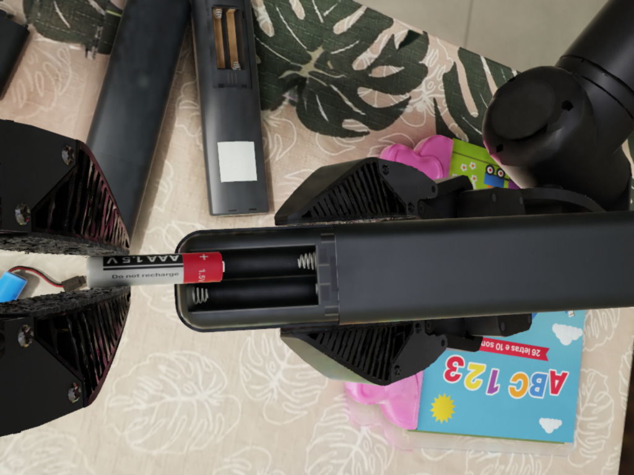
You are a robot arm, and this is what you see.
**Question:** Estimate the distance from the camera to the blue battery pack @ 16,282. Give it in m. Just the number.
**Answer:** 0.388

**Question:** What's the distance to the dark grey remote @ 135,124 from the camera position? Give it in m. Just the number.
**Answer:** 0.418

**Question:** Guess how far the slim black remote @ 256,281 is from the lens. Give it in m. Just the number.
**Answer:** 0.227

